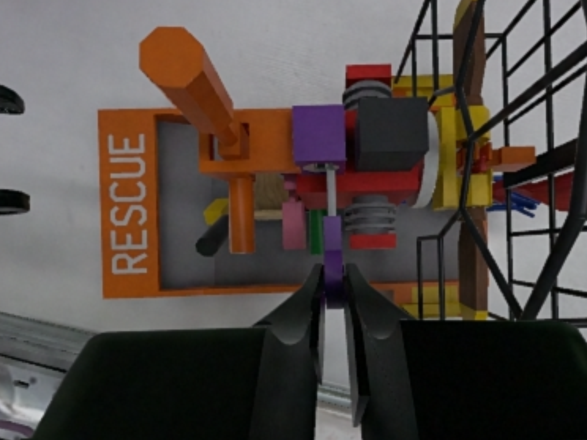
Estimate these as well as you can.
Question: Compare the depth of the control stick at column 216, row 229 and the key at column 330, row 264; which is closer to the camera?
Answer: key

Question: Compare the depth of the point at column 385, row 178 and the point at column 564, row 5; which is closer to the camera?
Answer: point at column 385, row 178

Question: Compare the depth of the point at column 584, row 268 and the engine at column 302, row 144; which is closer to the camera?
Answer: engine at column 302, row 144

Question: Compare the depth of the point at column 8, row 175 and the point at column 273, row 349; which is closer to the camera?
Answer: point at column 273, row 349

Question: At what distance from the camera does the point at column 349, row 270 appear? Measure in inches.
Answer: 5.0

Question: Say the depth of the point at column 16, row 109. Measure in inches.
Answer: 5.5

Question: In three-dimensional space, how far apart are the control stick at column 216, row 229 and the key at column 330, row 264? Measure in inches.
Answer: 5.1

